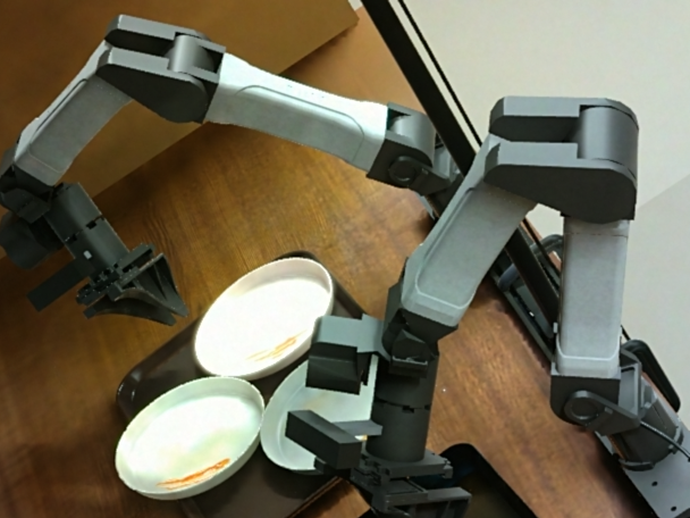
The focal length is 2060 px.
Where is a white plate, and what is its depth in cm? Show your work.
Location: (272, 292)
Edge pixels: (204, 367), (327, 274)
Size in pixels = sqrt((327 - 204)^2 + (367 - 274)^2) = 154 px
Real size: about 18.4 cm
Depth = focal length * real size / size in pixels = 2060 * 18.4 / 154 = 246.1 cm
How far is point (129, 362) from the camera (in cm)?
256.7
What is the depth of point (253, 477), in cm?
228.6
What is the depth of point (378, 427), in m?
1.929
